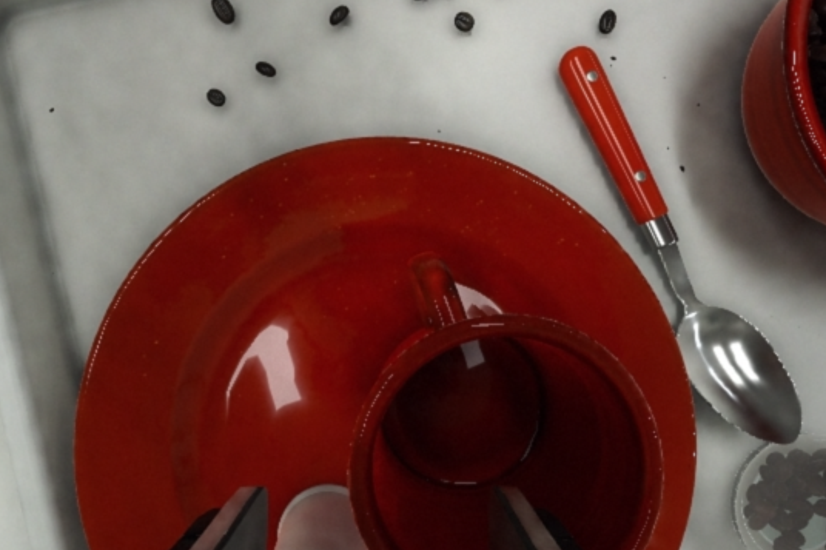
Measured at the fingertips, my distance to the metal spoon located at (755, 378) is 189 mm.
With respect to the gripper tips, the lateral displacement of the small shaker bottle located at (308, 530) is 28 mm left.
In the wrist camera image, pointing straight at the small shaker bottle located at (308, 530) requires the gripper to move down.
